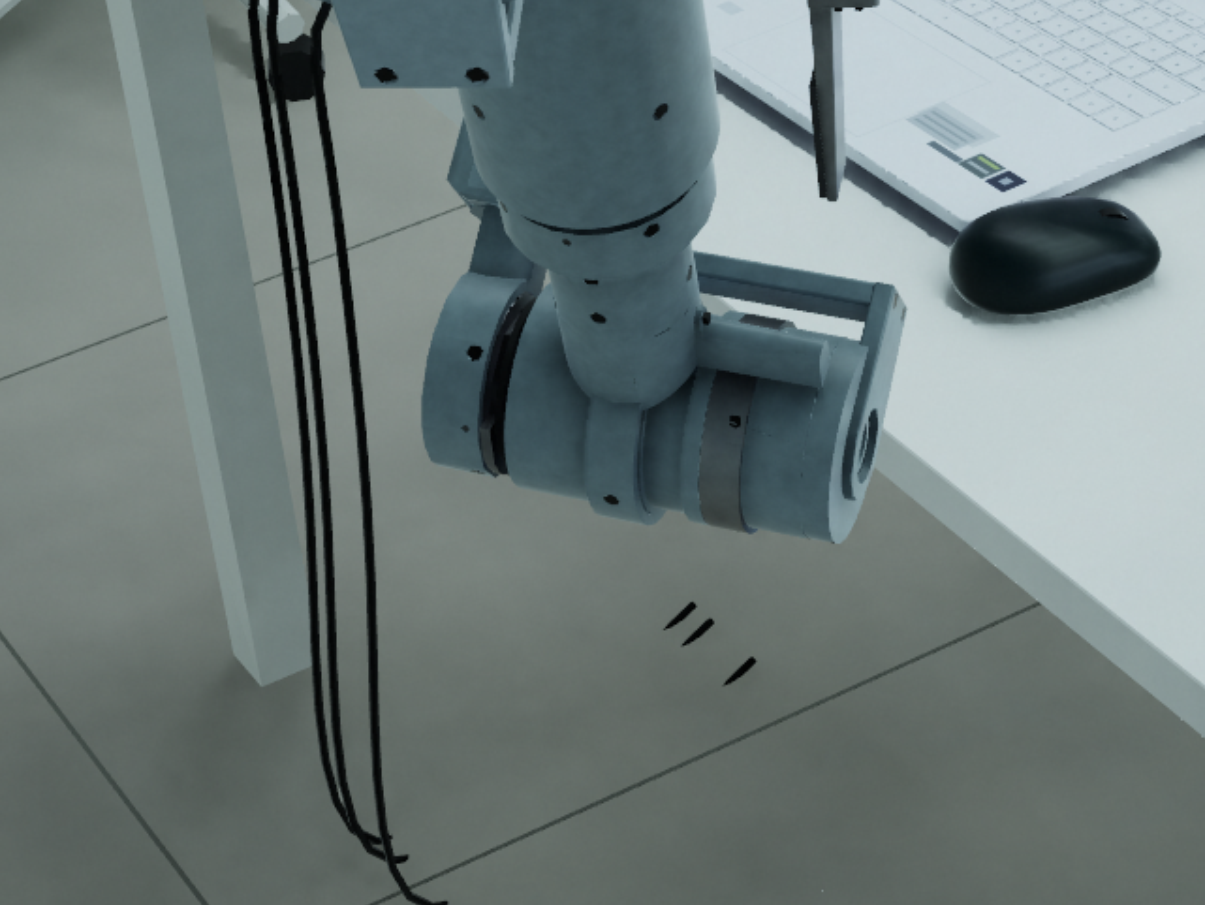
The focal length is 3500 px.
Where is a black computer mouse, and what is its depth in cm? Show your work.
Pixel: (1034, 253)
Edges: (949, 274), (1153, 233)
Size in pixels = √((1153 − 949)² + (274 − 233)²) = 208 px
True size ≈ 9.4 cm
Distance = focal length × true size / size in pixels = 3500 × 9.4 / 208 = 158.2 cm
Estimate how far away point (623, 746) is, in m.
2.521
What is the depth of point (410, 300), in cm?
306.7
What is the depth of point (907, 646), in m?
2.583
